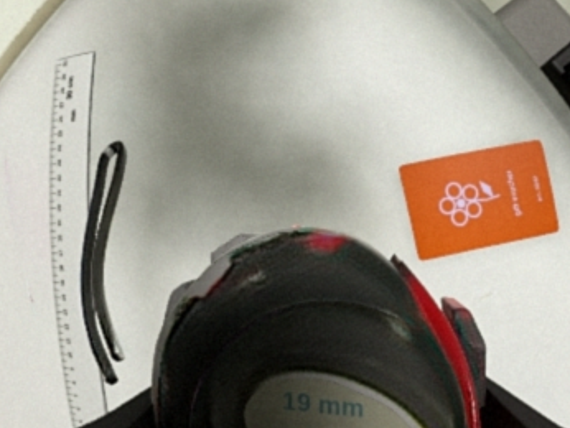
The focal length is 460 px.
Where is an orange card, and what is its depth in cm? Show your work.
Position in the image: (490, 214)
Edge pixels: (469, 151), (489, 246)
Apparent size = sqrt((489 - 469)^2 + (246 - 151)^2) = 97 px
Physical size: about 5.5 cm
Depth = focal length * physical size / apparent size = 460 * 5.5 / 97 = 26.1 cm
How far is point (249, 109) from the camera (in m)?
0.25
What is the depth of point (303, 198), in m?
0.26
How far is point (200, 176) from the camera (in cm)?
25.9
